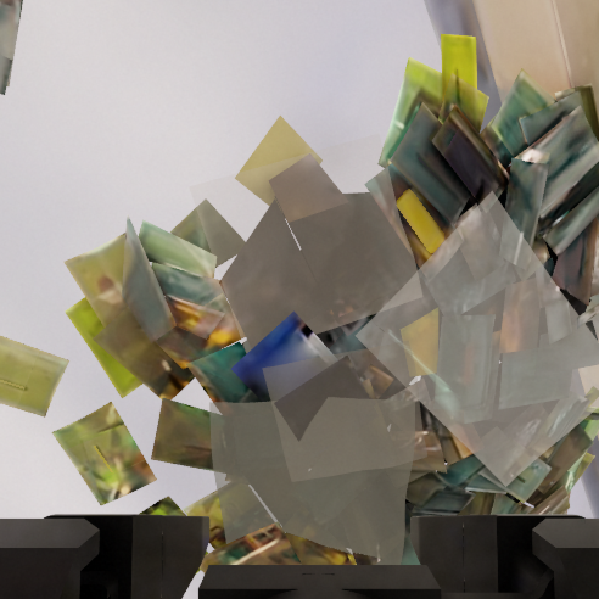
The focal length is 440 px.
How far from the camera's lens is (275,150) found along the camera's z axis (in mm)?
177

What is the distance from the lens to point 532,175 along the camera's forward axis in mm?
199

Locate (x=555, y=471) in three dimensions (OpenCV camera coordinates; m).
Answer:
(0.146, 0.101, 0.243)

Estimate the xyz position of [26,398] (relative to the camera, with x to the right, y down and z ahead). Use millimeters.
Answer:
(-114, 43, 178)

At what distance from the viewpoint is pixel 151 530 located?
128 millimetres

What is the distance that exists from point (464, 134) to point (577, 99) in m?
0.065

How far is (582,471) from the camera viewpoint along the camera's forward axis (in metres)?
0.253

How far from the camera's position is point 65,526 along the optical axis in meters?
0.108

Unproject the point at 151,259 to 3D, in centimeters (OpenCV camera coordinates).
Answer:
(-6.1, -1.4, 18.1)

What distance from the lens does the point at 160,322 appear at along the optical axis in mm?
180

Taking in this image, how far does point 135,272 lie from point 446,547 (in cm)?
15.3

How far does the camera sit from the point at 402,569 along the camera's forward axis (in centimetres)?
9.0

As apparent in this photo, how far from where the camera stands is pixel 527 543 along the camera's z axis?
116 millimetres

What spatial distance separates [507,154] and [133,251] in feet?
0.547

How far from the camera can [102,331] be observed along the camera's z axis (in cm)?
17.8
